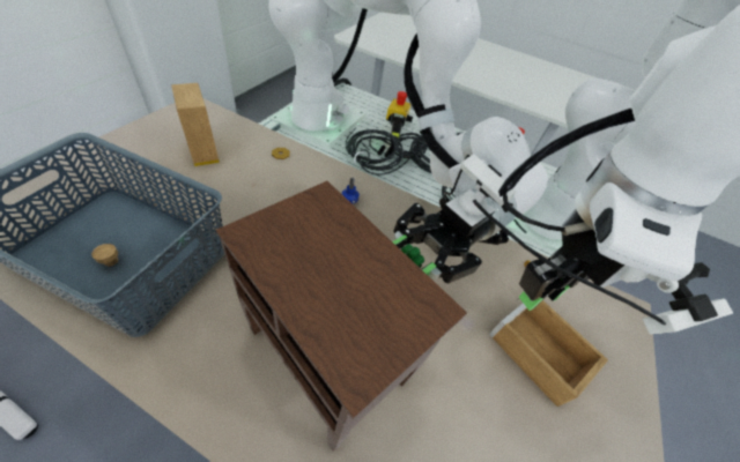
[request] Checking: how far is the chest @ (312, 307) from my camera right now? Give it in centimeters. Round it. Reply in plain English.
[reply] From the viewpoint of this photo, the chest @ (312, 307) is 32 cm away.
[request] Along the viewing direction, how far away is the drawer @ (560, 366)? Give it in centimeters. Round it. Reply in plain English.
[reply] In this image, the depth of the drawer @ (560, 366) is roughly 56 cm.
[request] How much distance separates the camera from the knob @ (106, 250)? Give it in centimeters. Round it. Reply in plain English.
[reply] The knob @ (106, 250) lies at roughly 55 cm from the camera.
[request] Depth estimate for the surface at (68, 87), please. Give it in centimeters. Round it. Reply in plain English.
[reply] The depth at the surface at (68, 87) is 158 cm.
